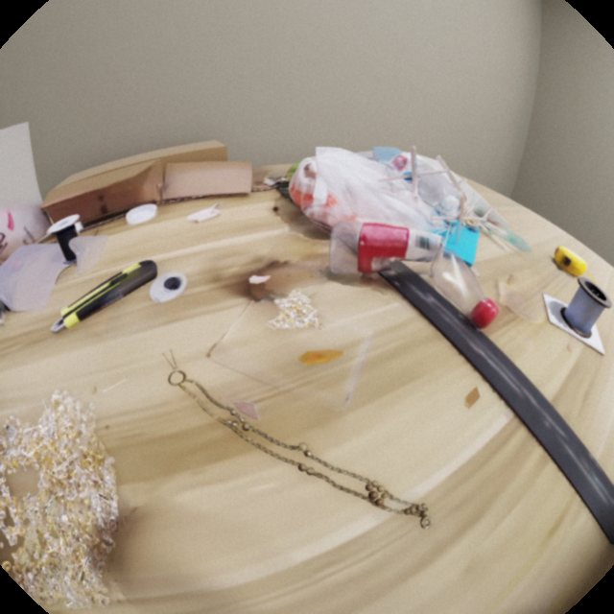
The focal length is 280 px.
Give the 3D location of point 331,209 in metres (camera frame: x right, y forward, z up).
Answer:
(0.033, 0.353, 0.130)

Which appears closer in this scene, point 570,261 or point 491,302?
point 491,302

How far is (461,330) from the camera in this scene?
25.6 cm

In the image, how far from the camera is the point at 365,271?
289mm

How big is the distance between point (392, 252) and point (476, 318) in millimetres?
114

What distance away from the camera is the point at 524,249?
0.408 m

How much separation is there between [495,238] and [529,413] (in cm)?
40.3

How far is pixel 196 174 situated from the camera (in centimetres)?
51.4

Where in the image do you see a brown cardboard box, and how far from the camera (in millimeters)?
(111, 193), 433 millimeters

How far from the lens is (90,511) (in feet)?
0.350

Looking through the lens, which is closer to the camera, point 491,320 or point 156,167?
point 491,320

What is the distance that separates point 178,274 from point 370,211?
274mm

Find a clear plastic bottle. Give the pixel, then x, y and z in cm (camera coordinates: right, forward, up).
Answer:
(388, 245), at (8.0, 26.1, 6.1)

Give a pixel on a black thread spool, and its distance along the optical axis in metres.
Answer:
[64,225], 0.298 metres

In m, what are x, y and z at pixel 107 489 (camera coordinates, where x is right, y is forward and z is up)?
(-0.134, 0.123, -0.123)

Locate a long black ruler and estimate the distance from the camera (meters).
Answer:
(452, 329), 0.256 meters

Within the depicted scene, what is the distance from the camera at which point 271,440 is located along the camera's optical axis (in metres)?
0.170

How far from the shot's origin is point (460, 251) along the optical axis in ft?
1.239

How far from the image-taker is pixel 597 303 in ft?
0.737

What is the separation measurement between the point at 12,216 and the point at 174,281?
434mm

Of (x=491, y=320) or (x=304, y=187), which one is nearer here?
(x=491, y=320)
